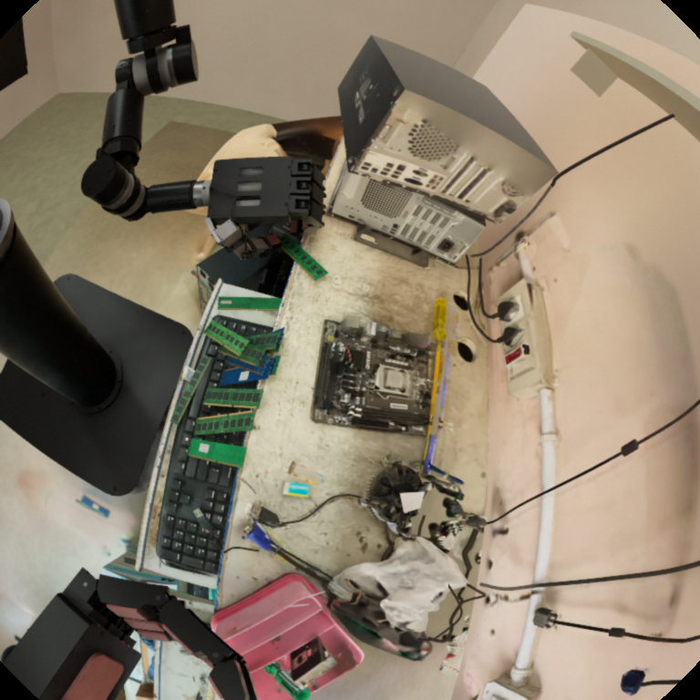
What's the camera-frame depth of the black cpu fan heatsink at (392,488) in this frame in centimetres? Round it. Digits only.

43

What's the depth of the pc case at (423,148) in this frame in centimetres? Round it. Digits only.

44

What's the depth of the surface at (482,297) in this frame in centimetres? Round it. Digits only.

69

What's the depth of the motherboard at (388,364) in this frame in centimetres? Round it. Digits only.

55

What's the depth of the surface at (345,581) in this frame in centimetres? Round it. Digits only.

36

